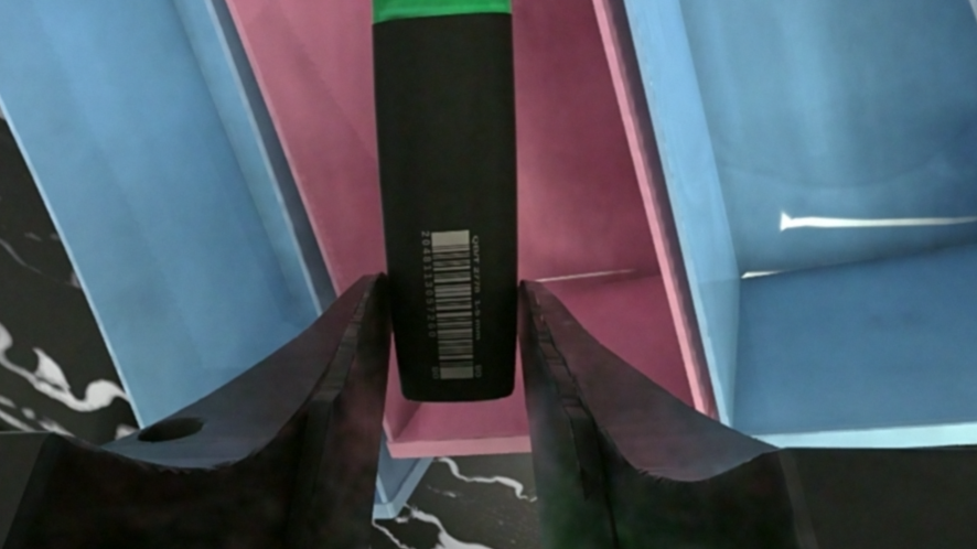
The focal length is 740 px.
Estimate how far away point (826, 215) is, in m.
0.20
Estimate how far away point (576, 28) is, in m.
0.20
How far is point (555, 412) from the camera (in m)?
0.10
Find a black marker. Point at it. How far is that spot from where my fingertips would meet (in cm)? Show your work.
Where the fingertips would meet: pixel (452, 272), depth ≈ 14.4 cm
Black marker: pixel (451, 146), depth ≈ 14.0 cm
Forward = object depth - fingertip depth = 14.0 - 14.4 = -0.4 cm
Right of the fingertips ≈ 0.0 cm
Down from the fingertips ≈ -2.4 cm
Distance = √(forward² + right² + down²) = √((-0.4)² + 0.0² + (-2.4)²) = 2.4 cm
